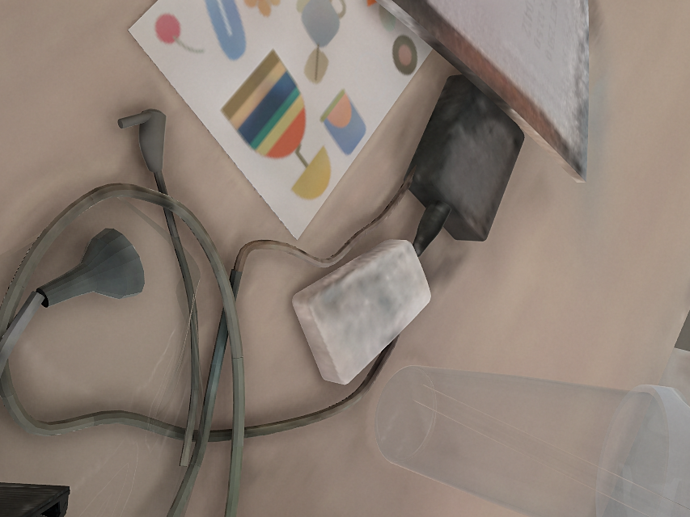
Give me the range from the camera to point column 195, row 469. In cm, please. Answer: 40.6 centimeters or so.
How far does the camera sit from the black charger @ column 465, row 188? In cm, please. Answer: Roughly 54.3 centimeters.
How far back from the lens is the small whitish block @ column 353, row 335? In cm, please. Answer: Maybe 48.1 centimeters.
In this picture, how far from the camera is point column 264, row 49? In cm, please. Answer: Close to 44.1 centimeters.
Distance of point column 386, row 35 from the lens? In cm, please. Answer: Point column 386, row 35 sits about 51.3 centimeters away.
